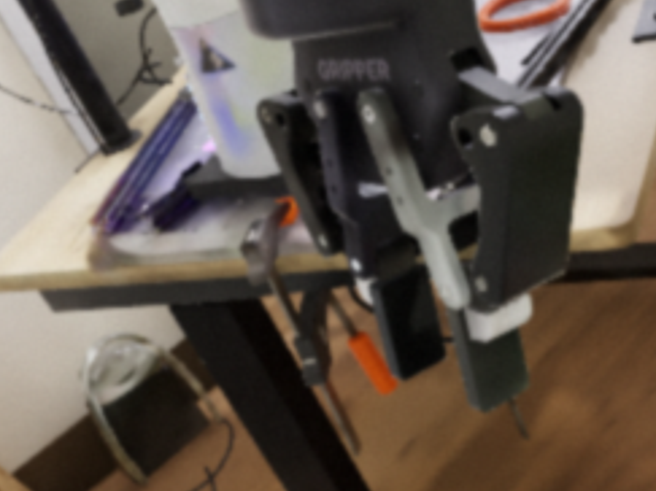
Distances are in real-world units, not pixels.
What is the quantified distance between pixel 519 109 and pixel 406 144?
0.044 meters

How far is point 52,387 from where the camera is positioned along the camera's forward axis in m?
1.947

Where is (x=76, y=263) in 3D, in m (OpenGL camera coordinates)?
(-0.238, -0.018, -0.994)

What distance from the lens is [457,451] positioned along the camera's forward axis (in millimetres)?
1675

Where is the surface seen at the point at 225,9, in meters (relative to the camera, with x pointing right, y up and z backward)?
(-0.080, 0.191, -0.828)

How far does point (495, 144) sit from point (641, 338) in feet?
5.140

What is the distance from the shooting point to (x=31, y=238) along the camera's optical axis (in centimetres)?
108.2

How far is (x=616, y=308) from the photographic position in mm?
1801

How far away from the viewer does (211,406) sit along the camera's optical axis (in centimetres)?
199.9

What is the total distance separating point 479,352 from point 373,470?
57.99 inches

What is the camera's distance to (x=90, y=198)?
1.112m

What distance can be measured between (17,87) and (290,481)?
37.13 inches

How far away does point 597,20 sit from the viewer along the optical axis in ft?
3.276

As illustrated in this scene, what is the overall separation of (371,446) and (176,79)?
2.581 ft

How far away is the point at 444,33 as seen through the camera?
0.862ft

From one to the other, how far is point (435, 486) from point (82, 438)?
2.464 ft

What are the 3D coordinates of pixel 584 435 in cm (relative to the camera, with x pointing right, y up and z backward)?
(42.8, -31.8, -157.9)

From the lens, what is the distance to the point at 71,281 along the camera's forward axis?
995 mm
